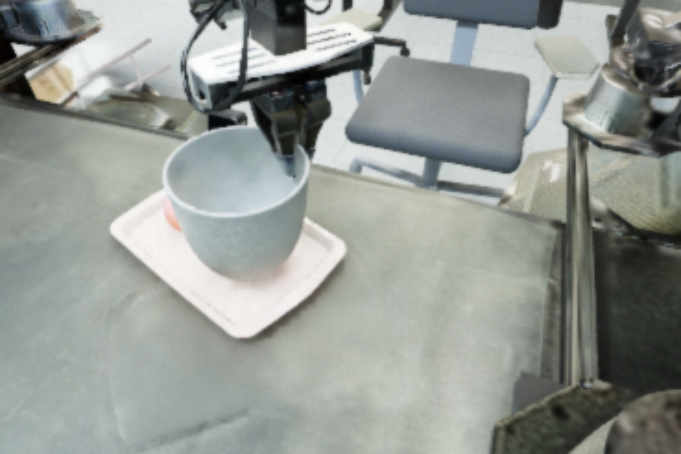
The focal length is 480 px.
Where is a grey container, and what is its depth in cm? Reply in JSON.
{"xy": [250, 233], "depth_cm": 38.5}
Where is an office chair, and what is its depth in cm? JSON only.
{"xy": [395, 115], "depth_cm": 130.0}
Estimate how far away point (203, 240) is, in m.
0.397
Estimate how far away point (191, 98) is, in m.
0.360
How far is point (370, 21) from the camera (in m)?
1.211
